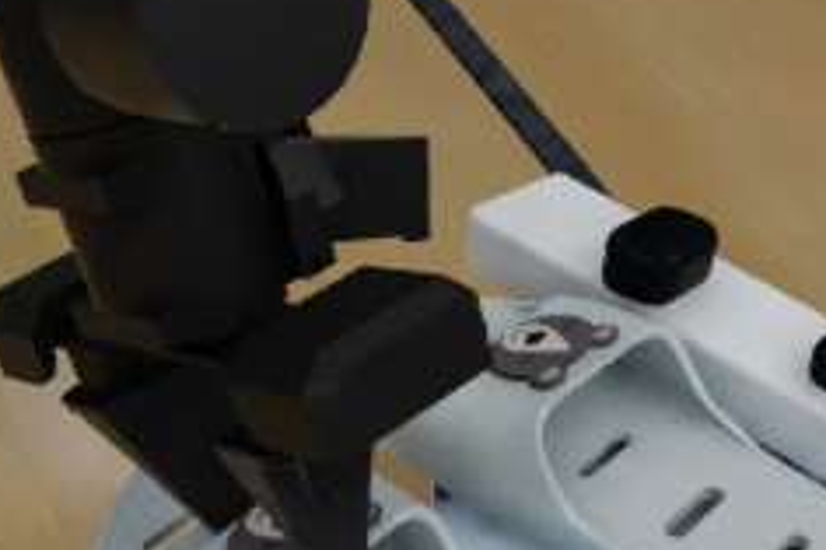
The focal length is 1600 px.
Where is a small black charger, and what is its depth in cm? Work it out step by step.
Position in the image: (635, 253)
Edges: (606, 245), (713, 267)
Span in the image = √((713 - 606)² + (267 - 245)²) = 109 px
Actual span ≈ 4.6 cm
Depth = focal length · actual span / span in the image = 1600 · 4.6 / 109 = 67.5 cm
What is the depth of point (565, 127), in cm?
105.9
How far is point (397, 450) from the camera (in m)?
0.619
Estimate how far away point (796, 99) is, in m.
1.091
